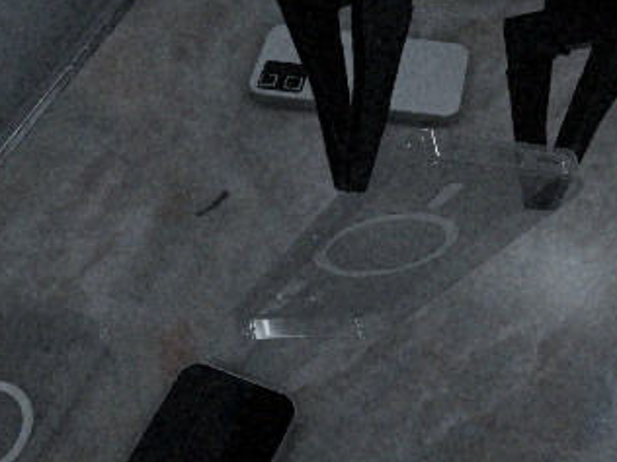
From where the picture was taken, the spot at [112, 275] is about 512 mm away.
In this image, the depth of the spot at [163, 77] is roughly 602 mm.
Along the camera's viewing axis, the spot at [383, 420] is 441 mm out.
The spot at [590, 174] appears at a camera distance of 514 mm.
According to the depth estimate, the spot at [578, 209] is 500 mm from the camera.
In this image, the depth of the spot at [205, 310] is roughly 491 mm.
